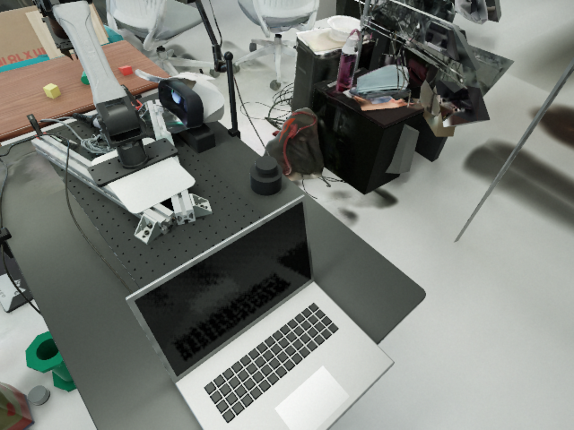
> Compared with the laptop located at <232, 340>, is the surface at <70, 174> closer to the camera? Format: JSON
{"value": false}
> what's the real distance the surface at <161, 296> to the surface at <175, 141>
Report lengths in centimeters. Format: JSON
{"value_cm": 61.4}
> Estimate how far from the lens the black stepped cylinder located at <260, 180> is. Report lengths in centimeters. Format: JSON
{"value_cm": 88.1}
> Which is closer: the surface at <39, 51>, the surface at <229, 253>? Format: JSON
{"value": "surface at <229, 253>"}
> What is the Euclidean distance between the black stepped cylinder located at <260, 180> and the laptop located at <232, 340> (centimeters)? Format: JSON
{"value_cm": 38.0}
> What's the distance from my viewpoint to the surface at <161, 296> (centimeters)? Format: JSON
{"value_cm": 51.2}
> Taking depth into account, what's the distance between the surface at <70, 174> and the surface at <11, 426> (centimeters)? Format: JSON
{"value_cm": 83.4}
